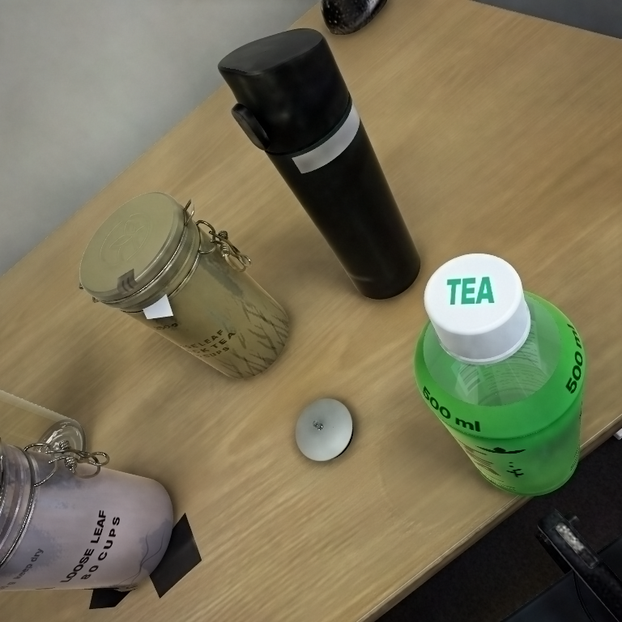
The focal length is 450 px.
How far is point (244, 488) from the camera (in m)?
0.382
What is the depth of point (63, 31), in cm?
69.5
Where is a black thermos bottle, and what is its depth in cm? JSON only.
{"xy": [344, 203], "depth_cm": 31.0}
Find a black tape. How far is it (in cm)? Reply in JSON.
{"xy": [176, 555], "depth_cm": 38.0}
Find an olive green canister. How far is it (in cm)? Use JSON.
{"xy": [119, 261], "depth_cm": 31.9}
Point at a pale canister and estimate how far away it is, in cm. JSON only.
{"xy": [107, 540], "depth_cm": 33.3}
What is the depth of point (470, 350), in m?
0.149
